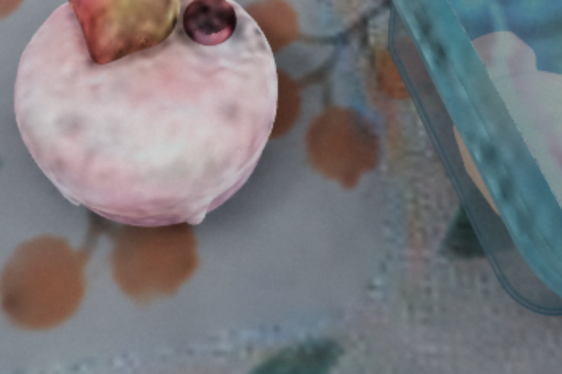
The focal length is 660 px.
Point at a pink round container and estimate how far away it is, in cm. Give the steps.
Pixel: (188, 73)
Edges: (40, 27), (254, 169)
Apparent span = √((254 − 40)² + (169 − 27)²) = 257 px
Real span ≈ 6.6 cm
Distance = focal length × real span / apparent span = 660 × 6.6 / 257 = 16.9 cm
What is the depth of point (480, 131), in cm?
13.5
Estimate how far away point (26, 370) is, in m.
0.159
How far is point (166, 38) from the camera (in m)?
0.164
